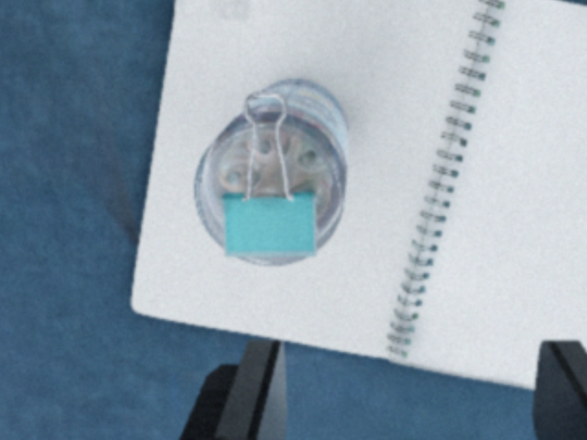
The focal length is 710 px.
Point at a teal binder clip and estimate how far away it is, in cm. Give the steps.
Position in the image: (290, 226)
Edges: (264, 91), (271, 256)
Size in pixels = √((271 - 264)² + (256 - 91)²) = 165 px
Physical size ≈ 5.4 cm
Distance = focal length · physical size / size in pixels = 710 · 5.4 / 165 = 23.2 cm
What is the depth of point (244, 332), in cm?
40.8
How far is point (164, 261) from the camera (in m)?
0.39
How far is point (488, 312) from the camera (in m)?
0.41
